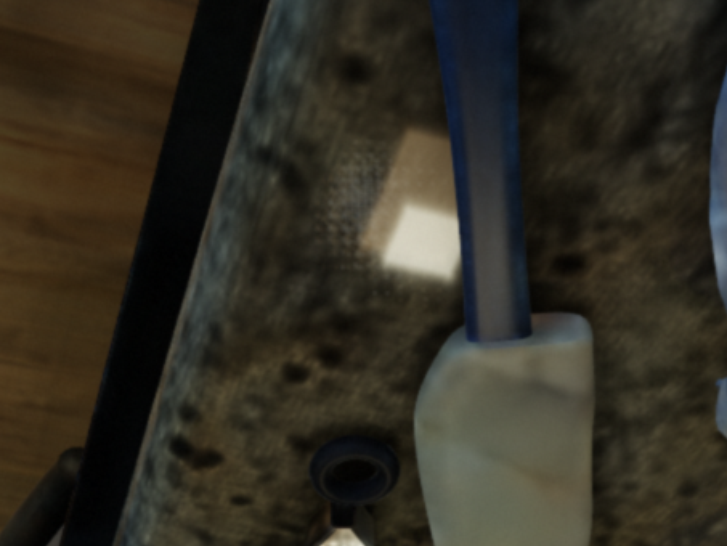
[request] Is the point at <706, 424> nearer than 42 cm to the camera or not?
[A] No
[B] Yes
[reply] [B] Yes
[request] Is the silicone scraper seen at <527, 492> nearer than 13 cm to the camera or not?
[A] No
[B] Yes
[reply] [A] No
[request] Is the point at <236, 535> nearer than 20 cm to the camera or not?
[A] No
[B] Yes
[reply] [A] No
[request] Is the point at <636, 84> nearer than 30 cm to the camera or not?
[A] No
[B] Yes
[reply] [B] Yes
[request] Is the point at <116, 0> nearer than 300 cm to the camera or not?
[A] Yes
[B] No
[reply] [A] Yes
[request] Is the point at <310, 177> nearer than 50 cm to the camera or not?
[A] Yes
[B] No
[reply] [A] Yes
